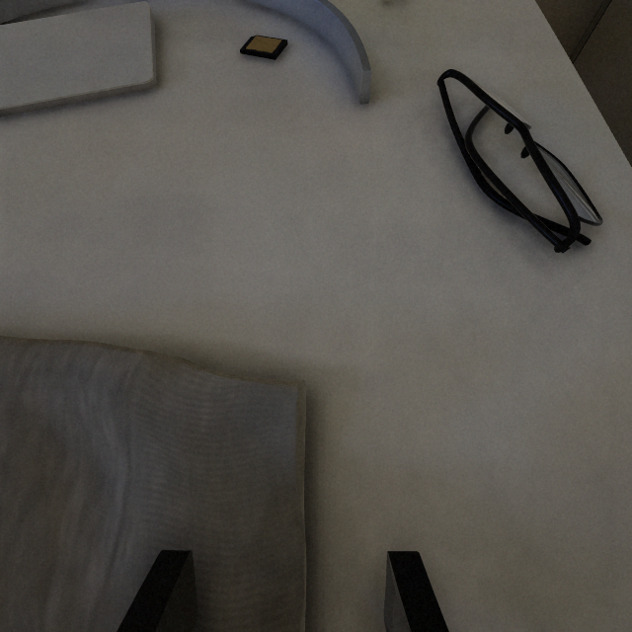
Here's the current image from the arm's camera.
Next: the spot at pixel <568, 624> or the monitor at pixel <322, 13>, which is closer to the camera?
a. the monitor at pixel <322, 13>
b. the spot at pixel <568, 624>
b
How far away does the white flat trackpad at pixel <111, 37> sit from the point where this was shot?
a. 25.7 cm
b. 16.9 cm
a
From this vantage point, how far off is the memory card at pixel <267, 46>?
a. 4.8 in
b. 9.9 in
b
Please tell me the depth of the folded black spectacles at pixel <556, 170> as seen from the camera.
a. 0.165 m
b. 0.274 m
a
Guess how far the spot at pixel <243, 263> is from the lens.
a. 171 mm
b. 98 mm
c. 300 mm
a
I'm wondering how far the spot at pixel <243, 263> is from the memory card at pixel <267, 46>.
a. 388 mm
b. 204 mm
b
